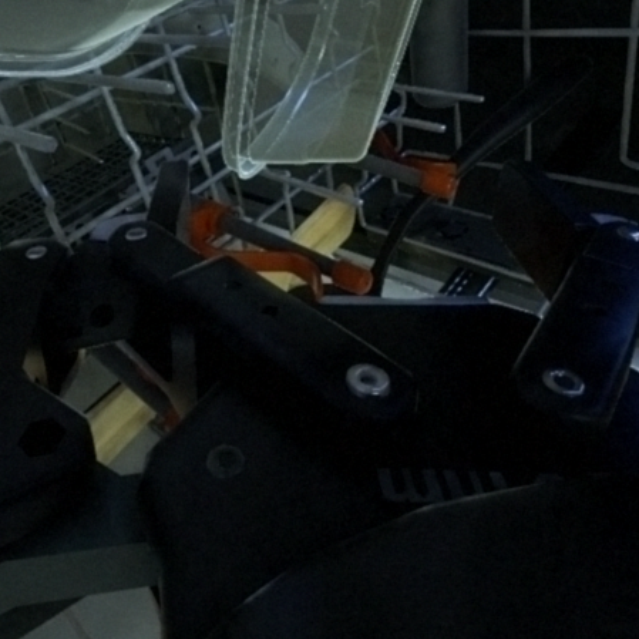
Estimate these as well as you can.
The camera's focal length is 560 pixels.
Tell me the distance from the camera to the dish rack at (440, 80). (in inches) A rough figure will do. Return JSON.
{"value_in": 14}

Which is nearer to us in this shot, the spot at pixel (207, 501) or the spot at pixel (407, 236)? Return JSON.
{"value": "spot at pixel (207, 501)"}

The black utensil at (513, 113) to the spot at pixel (252, 470), how far (inches)? A rough figure will do. Return JSON.
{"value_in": 13}

How far into the scene is the spot at pixel (625, 296), counting from the camera (inches)? A rough figure will do. Return JSON.
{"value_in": 4}

So how far away from us is the black utensil at (513, 113) in this picture (inches)? A rough figure will do. Return JSON.
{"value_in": 14}

I'd like the distance from the camera to the spot at pixel (252, 470). (in inches) A rough figure will do. Return JSON.
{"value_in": 3}

